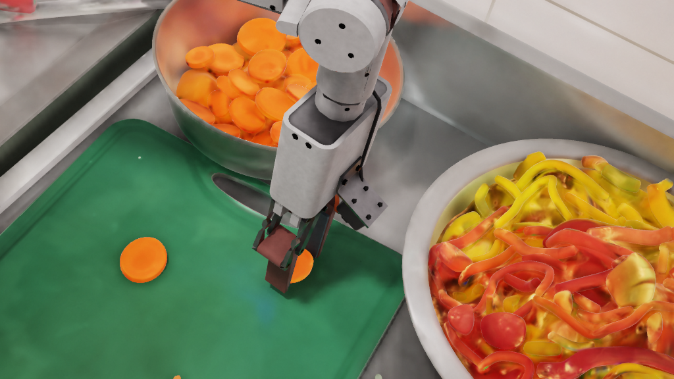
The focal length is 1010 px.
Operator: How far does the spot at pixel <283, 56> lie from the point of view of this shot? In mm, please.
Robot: 946 mm
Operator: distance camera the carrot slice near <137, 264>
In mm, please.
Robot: 834 mm
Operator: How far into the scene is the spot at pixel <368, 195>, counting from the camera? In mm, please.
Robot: 746 mm
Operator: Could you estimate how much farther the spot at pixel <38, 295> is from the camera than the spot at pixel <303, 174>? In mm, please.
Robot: 113 mm
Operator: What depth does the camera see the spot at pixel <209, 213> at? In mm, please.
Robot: 887 mm
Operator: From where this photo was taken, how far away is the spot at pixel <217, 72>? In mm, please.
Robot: 956 mm
